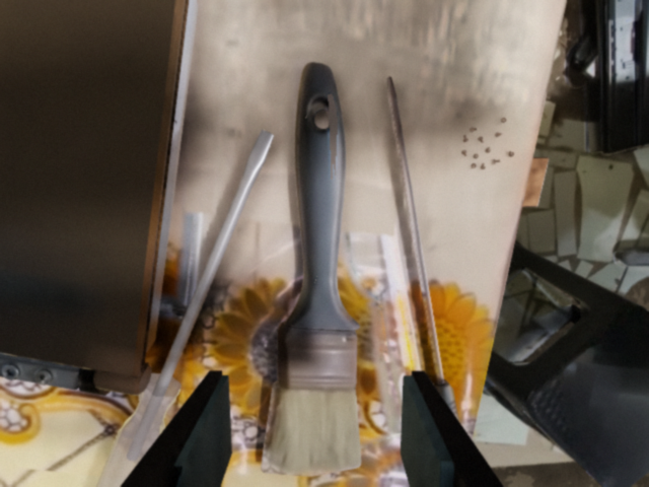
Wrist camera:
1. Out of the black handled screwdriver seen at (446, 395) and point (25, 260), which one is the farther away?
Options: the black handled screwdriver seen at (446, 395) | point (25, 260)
the black handled screwdriver seen at (446, 395)
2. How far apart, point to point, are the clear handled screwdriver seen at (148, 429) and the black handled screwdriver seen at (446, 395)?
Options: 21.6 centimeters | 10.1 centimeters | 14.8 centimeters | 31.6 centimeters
14.8 centimeters
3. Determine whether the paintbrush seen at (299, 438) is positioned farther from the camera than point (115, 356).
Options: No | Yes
Yes
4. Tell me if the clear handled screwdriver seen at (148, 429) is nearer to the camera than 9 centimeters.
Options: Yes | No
No
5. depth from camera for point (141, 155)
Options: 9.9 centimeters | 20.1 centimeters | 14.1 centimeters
14.1 centimeters
